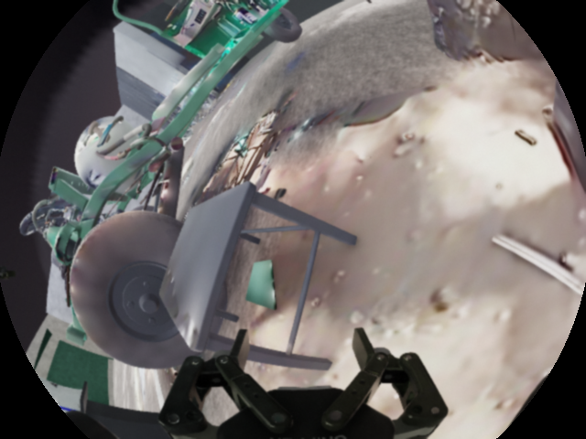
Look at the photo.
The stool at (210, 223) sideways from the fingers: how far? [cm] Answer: 11 centimeters left
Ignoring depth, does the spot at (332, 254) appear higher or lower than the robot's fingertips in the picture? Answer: Higher
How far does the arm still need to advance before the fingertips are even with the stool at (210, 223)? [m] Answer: 0.10 meters
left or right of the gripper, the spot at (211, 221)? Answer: Left
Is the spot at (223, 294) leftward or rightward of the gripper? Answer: Left
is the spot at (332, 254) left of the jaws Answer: Nope
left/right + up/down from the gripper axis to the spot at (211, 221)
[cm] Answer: 11 centimeters left, then 9 centimeters up
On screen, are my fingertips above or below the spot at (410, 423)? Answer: Above
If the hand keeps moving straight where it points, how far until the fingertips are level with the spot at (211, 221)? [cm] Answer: 10 centimeters
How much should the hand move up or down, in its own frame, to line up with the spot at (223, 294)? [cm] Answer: 12 centimeters down
